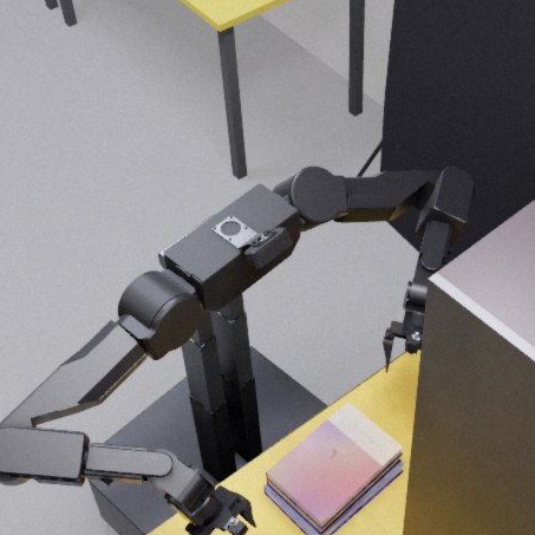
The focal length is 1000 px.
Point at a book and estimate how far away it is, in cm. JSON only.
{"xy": [335, 451], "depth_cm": 206.4}
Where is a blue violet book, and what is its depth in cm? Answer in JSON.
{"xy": [278, 501], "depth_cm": 206.6}
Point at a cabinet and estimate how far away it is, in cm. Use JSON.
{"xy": [511, 529], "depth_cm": 144.9}
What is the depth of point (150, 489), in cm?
266.2
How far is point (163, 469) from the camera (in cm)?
176.5
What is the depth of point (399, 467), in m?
2.11
